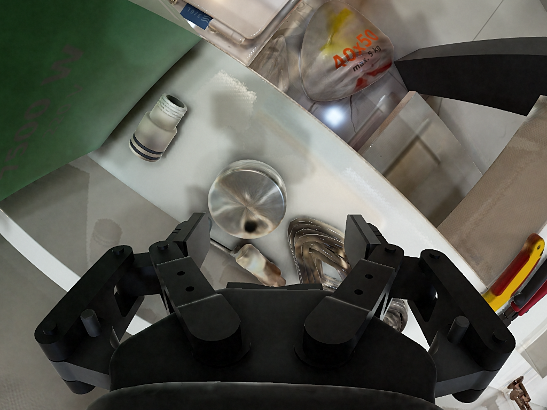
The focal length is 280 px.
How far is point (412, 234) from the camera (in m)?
0.22
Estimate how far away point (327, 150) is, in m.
0.19
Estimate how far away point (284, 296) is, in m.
0.08
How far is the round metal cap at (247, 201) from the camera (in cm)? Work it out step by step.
Physical size ≈ 5.7 cm
Endpoints: (247, 159), (247, 238)
Apparent size = 238 - 159 = 79 px
Distance = focal length * physical size / apparent size = 280 * 5.7 / 79 = 20.2 cm
